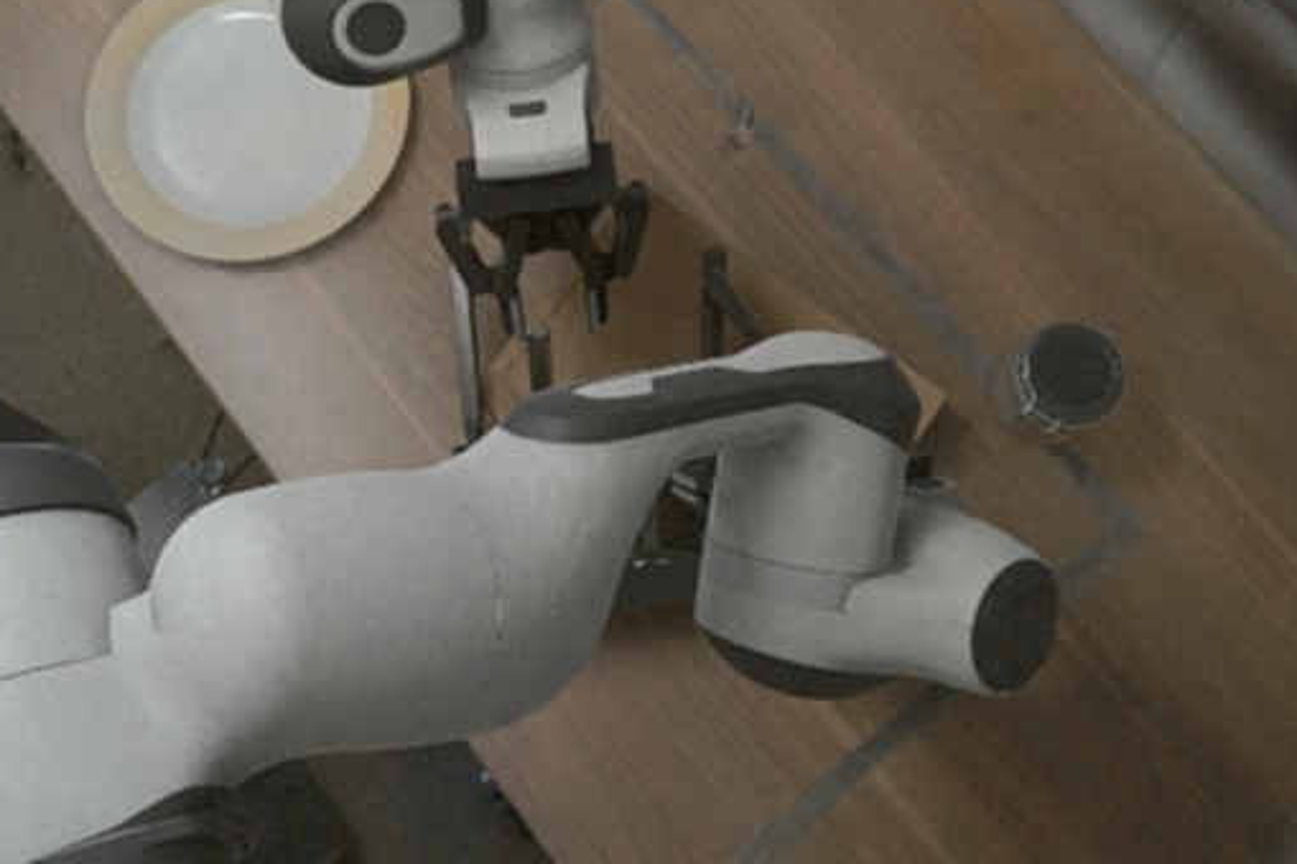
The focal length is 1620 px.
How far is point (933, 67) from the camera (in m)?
1.320
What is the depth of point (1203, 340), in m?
1.250
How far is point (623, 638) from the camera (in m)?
1.197
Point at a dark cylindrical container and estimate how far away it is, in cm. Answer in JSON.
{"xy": [1079, 378], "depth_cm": 115.4}
